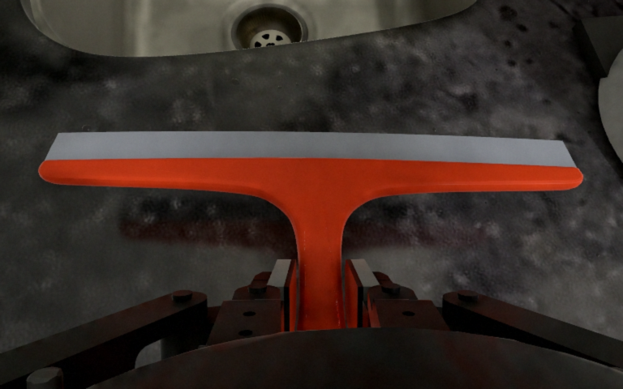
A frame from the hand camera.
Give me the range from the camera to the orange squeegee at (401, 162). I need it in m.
0.187 metres

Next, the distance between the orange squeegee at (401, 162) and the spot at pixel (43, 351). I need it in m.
0.149 metres

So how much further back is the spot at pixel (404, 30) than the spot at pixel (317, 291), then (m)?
0.137 metres

